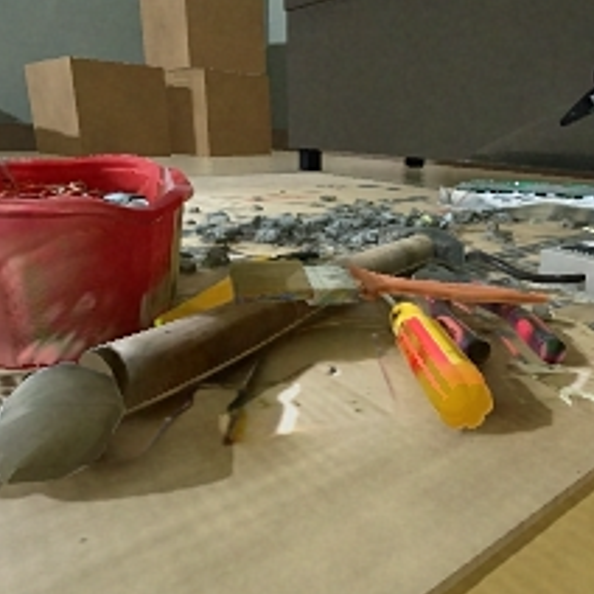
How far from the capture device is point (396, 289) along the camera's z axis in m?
0.290

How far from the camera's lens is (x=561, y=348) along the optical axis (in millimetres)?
253

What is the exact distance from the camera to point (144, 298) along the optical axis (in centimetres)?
27.9

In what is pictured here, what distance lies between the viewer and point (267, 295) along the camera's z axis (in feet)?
0.876

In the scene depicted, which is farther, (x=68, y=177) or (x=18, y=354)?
(x=68, y=177)

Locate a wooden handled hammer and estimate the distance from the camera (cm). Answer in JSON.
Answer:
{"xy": [239, 329], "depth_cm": 25.8}

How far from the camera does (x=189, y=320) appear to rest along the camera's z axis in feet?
0.808

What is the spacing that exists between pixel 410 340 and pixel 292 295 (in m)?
0.065

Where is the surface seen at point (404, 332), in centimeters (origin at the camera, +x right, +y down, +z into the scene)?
(5.7, 1.9, 25.8)

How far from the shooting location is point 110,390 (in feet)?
0.634

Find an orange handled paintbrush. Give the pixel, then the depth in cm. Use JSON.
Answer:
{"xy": [343, 284], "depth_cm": 28.0}

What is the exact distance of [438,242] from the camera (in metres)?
0.448

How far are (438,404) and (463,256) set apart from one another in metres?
0.280

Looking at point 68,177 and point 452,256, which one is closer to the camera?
point 68,177

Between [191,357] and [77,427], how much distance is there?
68mm

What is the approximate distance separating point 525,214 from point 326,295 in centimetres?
53.5

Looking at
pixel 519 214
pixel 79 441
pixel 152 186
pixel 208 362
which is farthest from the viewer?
pixel 519 214

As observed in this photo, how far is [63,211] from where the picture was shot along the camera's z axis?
225mm

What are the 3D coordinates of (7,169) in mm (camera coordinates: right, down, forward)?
(-190, -85, 368)
